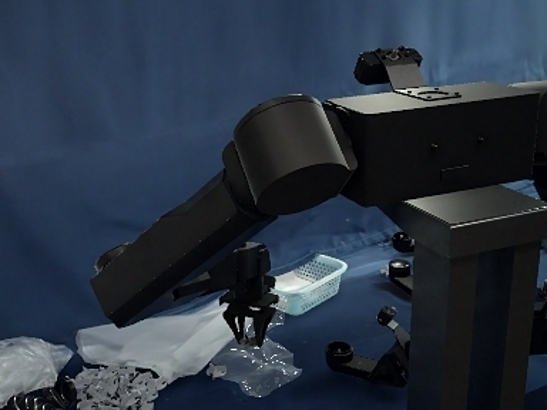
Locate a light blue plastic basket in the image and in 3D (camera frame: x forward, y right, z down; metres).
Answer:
(294,303), at (1.705, 0.047, 0.236)

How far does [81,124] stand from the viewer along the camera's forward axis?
140.8 cm

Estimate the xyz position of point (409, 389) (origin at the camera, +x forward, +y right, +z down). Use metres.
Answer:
(0.973, 0.181, 0.248)

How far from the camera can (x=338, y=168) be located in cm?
84.8

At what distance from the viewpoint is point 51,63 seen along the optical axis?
1.34 m

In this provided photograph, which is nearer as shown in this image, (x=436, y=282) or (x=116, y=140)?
(x=436, y=282)

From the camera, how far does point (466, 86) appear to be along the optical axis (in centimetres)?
100.3

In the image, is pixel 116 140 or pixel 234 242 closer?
pixel 234 242

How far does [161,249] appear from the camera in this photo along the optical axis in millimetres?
979

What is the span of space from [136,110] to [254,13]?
371 mm

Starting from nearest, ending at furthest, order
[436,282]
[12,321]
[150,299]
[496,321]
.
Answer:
[436,282]
[496,321]
[150,299]
[12,321]

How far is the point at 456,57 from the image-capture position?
6.742 feet

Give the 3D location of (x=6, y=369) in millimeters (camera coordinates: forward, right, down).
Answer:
(1331, -510, 314)

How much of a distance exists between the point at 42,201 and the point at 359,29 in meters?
0.93

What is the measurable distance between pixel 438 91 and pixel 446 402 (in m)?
0.40

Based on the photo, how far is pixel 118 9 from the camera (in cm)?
139.5

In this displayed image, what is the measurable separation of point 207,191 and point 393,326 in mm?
609

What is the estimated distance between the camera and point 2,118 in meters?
1.31
